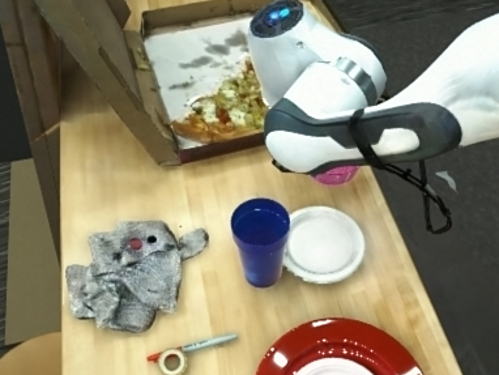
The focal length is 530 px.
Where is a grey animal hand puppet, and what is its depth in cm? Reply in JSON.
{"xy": [111, 295], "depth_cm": 83.9}
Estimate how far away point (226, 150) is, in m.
1.044
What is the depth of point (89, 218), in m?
0.965
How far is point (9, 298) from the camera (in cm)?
190.5
